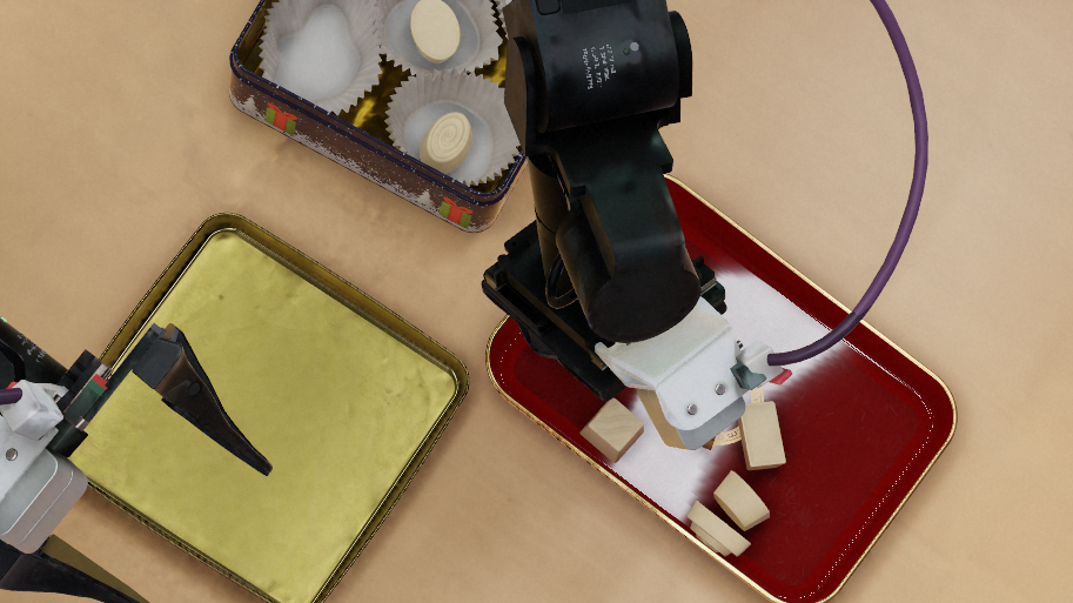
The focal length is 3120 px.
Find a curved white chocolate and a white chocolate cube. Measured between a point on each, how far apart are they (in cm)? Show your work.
Curved white chocolate: at (710, 527), depth ~ 170.5 cm
White chocolate cube: at (624, 426), depth ~ 172.3 cm
Difference in the image plane ~ 7.2 cm
Depth difference = 172.3 - 170.5 = 1.8 cm
Distance = sqrt(difference in the image plane**2 + depth difference**2) = sqrt(7.2**2 + 1.8**2) = 7.4 cm
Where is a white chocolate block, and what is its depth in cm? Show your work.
Pixel: (763, 448)
Opposite edges: (754, 403), (767, 468)
Span in the image = sqrt((767 - 754)**2 + (468 - 403)**2) = 66 px
Real span ~ 3.8 cm
Distance = focal length * real span / span in the image = 3120 * 3.8 / 66 = 179.6 cm
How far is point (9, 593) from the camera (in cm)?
166.1
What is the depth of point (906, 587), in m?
1.741
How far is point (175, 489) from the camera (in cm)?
169.2
